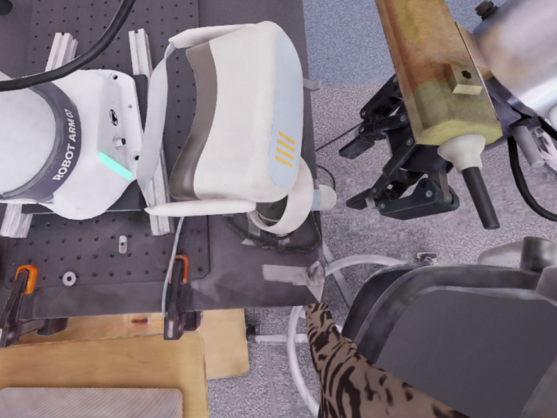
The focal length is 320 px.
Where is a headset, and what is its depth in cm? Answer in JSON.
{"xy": [247, 151], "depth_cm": 24.8}
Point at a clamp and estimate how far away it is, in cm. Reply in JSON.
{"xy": [5, 330], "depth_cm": 41.6}
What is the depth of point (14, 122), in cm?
26.5
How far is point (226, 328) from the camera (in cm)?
117.0
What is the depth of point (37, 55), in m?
0.550
